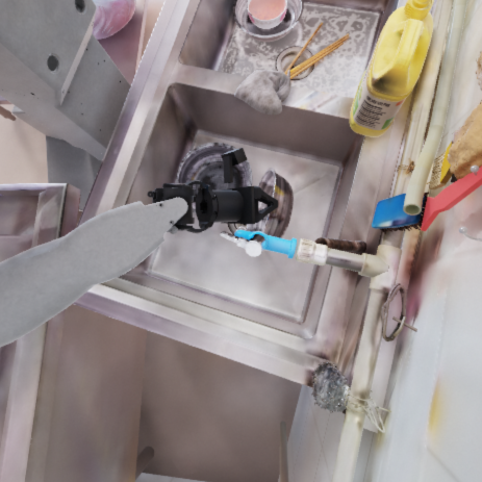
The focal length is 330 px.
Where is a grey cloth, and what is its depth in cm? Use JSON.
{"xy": [260, 84], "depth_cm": 69.6}
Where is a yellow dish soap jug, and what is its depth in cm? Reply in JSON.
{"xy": [404, 68], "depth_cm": 46.7}
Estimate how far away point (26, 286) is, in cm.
42.7
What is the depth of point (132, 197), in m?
0.728
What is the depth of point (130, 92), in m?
0.739
